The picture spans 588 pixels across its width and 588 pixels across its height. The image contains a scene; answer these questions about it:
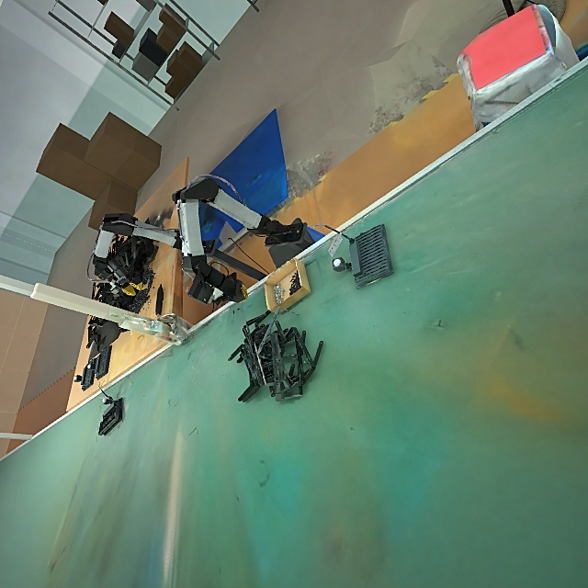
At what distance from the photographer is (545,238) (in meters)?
0.827

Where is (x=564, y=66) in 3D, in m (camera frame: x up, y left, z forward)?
(0.757, -0.900, 1.243)

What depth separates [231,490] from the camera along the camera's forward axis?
121.6 centimetres

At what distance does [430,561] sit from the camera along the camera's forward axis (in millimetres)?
767

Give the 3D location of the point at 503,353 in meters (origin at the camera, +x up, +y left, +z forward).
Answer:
(-0.128, -0.451, 0.806)

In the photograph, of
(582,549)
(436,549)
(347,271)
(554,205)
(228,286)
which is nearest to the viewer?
(582,549)

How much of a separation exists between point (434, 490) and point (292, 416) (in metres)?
0.460

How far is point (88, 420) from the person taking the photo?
7.190 ft

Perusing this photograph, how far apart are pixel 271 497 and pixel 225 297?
658 millimetres

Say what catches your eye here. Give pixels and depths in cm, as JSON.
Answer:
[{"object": "black ribbed panel", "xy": [373, 243], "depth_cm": 113.5}, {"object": "tan cardboard box", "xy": [287, 274], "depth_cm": 137.9}]

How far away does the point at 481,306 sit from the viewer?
871 mm

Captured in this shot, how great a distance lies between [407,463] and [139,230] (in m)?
1.472

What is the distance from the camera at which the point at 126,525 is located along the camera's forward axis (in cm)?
156.0

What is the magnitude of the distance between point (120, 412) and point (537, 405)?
1.858 m

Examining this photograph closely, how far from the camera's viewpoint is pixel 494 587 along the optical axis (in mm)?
684

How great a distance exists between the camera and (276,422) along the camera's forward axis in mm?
1185

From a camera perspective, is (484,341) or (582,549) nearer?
(582,549)

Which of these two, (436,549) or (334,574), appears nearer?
(436,549)
